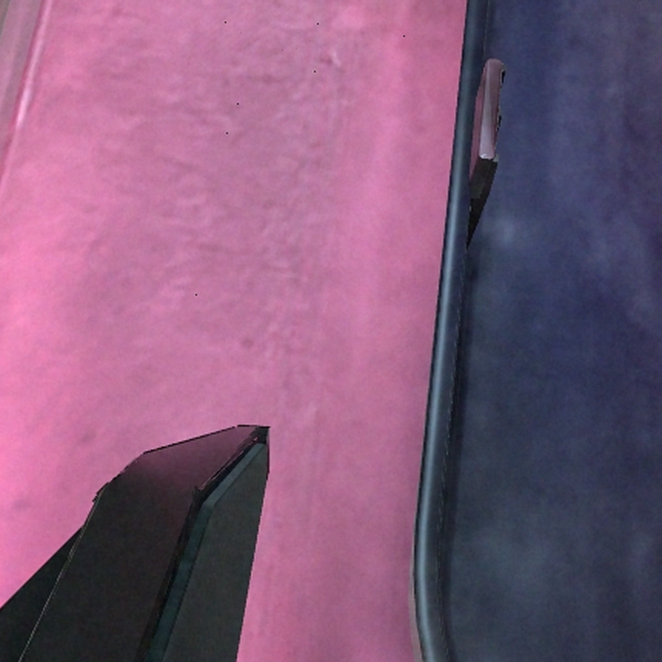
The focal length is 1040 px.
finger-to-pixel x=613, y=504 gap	90 mm
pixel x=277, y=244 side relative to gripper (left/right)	left
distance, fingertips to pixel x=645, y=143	123 mm
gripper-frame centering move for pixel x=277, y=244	left by 34 mm; down by 19 mm
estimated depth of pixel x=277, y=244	207 mm
